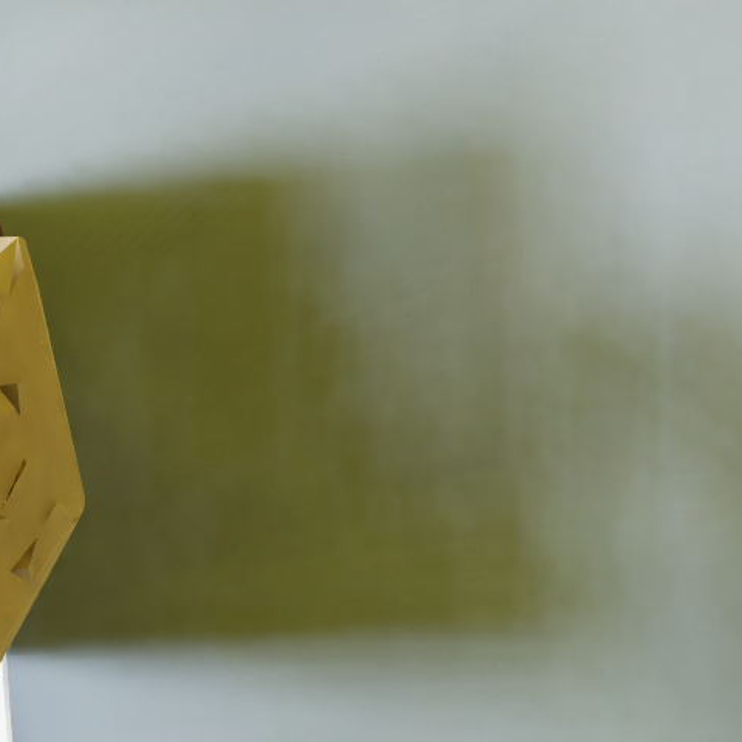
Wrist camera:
Query: State the lateral offset of point (x=580, y=209) with respect to the gripper tips.
Result: 2.4 centimetres right
Query: Straight-line distance, gripper fingertips to point (x=190, y=399)?
Result: 11.6 centimetres
Query: Would a 10 centimetres advance of the TCP along its approach vector fall short of point (x=580, y=209)? Return a boolean.
Result: false
